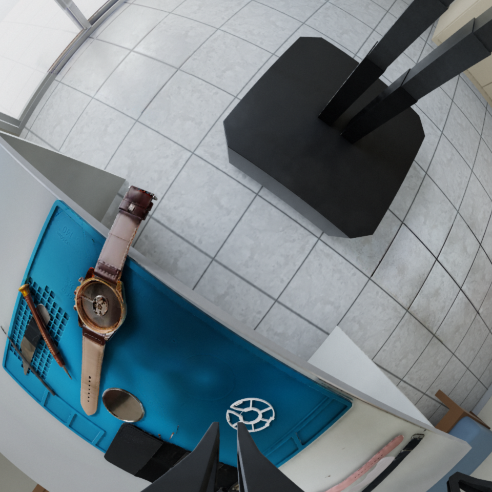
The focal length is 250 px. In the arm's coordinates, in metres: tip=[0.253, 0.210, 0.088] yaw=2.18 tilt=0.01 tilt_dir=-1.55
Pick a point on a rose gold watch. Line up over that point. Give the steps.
Rose gold watch: pixel (109, 311)
Spot straight below the gripper: (230, 353)
Offset right in the image ≈ -0.103 m
Offset up in the image ≈ 0.035 m
Image right, in the arm's axes = (cos(yaw), sin(yaw)) = (cos(2.18), sin(2.18)) = (-0.572, 0.820)
Image up, in the arm's axes = (-sin(yaw), cos(yaw)) = (-0.820, -0.572)
Move = offset right × image right + offset up × image up = -0.103 × (-0.572, 0.820) + 0.035 × (-0.820, -0.572) = (0.030, -0.104) m
Target = tip + move = (0.253, 0.210) + (0.030, -0.104) = (0.283, 0.106) m
Distance to move = √(0.030² + (-0.104)²) = 0.108 m
Lined up before the move (within 0.02 m)? 0.108 ≥ 0.02, so no
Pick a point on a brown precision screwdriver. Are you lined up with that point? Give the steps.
Brown precision screwdriver: pixel (54, 353)
Spot straight below the gripper: (230, 353)
Offset right in the image ≈ -0.179 m
Offset up in the image ≈ -0.015 m
Image right, in the arm's axes = (cos(yaw), sin(yaw)) = (cos(2.18), sin(2.18)) = (-0.572, 0.820)
Image up, in the arm's axes = (-sin(yaw), cos(yaw)) = (-0.820, -0.572)
Move = offset right × image right + offset up × image up = -0.179 × (-0.572, 0.820) + (-0.015) × (-0.820, -0.572) = (0.115, -0.138) m
Target = tip + move = (0.253, 0.210) + (0.115, -0.138) = (0.368, 0.072) m
Distance to move = √(0.115² + (-0.138)²) = 0.180 m
Lined up (within 0.02 m)? 0.180 ≥ 0.02, so no
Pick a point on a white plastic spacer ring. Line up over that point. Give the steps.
White plastic spacer ring: pixel (260, 414)
Spot straight below the gripper: (230, 353)
Offset right in the image ≈ 0.028 m
Offset up in the image ≈ -0.070 m
Image right, in the arm's axes = (cos(yaw), sin(yaw)) = (cos(2.18), sin(2.18)) = (-0.572, 0.820)
Image up, in the arm's axes = (-sin(yaw), cos(yaw)) = (-0.820, -0.572)
Move = offset right × image right + offset up × image up = 0.028 × (-0.572, 0.820) + (-0.070) × (-0.820, -0.572) = (0.041, 0.063) m
Target = tip + move = (0.253, 0.210) + (0.041, 0.063) = (0.294, 0.273) m
Distance to move = √(0.041² + 0.063²) = 0.075 m
Lined up before the move (within 0.02 m)? 0.075 ≥ 0.02, so no
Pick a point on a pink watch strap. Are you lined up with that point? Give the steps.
Pink watch strap: pixel (392, 444)
Spot straight below the gripper: (230, 353)
Offset right in the image ≈ 0.209 m
Offset up in the image ≈ -0.165 m
Image right, in the arm's axes = (cos(yaw), sin(yaw)) = (cos(2.18), sin(2.18)) = (-0.572, 0.820)
Image up, in the arm's axes = (-sin(yaw), cos(yaw)) = (-0.820, -0.572)
Move = offset right × image right + offset up × image up = 0.209 × (-0.572, 0.820) + (-0.165) × (-0.820, -0.572) = (0.016, 0.266) m
Target = tip + move = (0.253, 0.210) + (0.016, 0.266) = (0.269, 0.476) m
Distance to move = √(0.016² + 0.266²) = 0.266 m
Lined up (within 0.02 m)? 0.266 ≥ 0.02, so no
